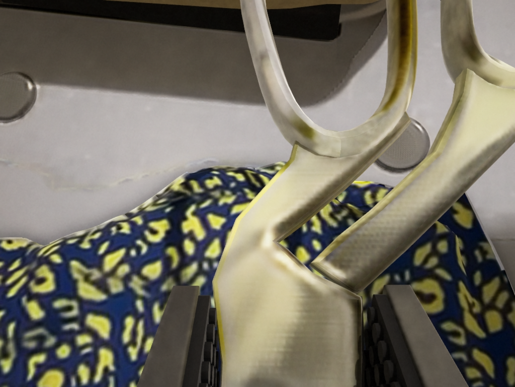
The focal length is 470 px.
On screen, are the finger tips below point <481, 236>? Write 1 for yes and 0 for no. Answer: 1.
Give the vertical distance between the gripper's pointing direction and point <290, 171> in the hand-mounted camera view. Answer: Point <290, 171> is 0.026 meters up.
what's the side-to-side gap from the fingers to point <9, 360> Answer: Should be 0.094 meters left.
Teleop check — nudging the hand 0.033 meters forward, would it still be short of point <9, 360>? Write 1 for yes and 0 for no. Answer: 1
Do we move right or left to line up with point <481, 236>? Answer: Hmm, right.
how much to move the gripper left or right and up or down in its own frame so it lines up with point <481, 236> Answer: You'd move 0.082 meters right and 0.036 meters down.
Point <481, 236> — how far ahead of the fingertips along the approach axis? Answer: 0.096 meters more.
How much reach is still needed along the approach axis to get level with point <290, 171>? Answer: 0.017 meters or so.
